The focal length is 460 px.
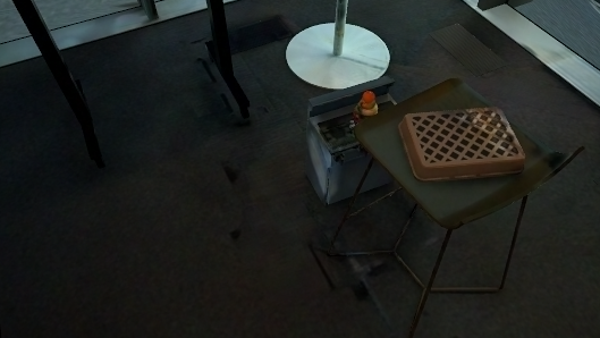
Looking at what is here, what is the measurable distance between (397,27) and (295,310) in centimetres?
187.7

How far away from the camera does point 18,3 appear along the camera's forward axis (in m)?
1.671

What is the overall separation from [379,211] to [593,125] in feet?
4.035

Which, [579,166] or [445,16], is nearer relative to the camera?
[579,166]

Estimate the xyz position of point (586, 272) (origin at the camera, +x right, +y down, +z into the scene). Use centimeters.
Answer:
(113.0, 40.9, 184.1)

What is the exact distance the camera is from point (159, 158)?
2.181 metres

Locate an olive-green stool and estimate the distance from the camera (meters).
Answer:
[457,211], 1.146 meters

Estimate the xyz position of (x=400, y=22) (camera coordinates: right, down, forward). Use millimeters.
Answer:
(623, -908, 2860)

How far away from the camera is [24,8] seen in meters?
1.691

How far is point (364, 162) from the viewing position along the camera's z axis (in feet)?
6.096

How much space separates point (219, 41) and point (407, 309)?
1465 millimetres

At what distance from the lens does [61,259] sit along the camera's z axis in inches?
72.78

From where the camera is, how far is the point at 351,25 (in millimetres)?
2821

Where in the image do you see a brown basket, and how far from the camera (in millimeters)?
(483,153), 1198 millimeters

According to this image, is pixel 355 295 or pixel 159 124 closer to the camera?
pixel 355 295

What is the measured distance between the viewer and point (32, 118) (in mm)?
2337

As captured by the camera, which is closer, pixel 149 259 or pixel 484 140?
pixel 484 140

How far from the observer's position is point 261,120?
233.7 centimetres

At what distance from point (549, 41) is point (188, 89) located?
6.885 feet
